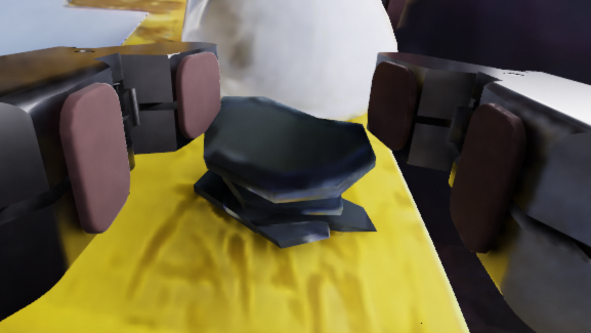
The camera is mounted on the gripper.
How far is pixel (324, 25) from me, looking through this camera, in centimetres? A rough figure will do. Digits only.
19
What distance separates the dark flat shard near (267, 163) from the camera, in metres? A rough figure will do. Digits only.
0.13
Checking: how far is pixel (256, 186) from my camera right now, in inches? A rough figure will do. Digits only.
5
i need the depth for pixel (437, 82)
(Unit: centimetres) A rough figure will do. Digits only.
10
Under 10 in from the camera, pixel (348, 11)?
yes
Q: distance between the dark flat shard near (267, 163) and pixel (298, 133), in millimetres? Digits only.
22
